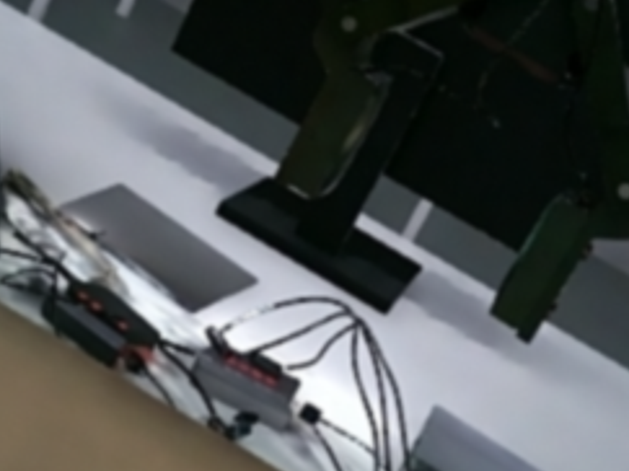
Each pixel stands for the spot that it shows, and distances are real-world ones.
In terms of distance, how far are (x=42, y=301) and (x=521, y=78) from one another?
596 millimetres

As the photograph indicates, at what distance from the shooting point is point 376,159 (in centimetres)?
139.0

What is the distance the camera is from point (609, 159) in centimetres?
35.9

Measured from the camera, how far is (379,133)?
1.382 m

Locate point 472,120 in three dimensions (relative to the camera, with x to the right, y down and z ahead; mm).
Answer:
(182, -132, 1366)

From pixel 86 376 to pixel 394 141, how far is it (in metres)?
0.539

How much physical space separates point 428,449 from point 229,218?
45.0cm

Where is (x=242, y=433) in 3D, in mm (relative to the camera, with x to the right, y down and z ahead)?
(-60, 166, 1008)

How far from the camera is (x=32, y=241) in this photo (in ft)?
3.727

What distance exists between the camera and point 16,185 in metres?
1.240

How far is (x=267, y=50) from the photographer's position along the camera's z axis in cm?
142.0

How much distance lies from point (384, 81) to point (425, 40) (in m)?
0.990

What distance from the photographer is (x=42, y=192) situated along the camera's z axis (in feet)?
4.015

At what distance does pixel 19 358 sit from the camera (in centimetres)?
95.1

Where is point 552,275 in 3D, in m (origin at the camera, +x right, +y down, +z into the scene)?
(0.076, 0.013, 0.375)

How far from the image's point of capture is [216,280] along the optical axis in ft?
4.154
